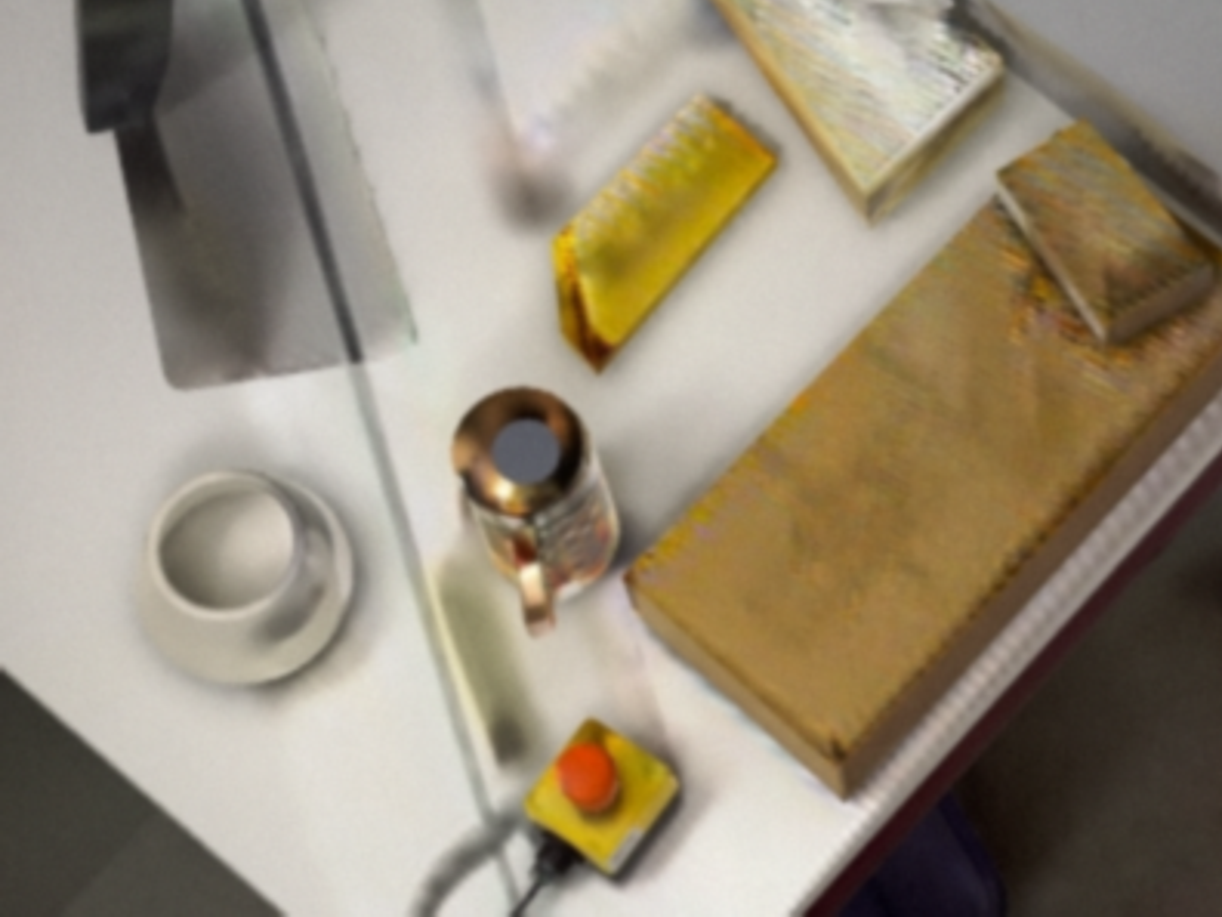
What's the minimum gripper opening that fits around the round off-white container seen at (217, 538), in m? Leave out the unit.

0.14

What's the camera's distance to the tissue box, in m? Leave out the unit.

4.06

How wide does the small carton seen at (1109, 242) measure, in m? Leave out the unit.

0.09

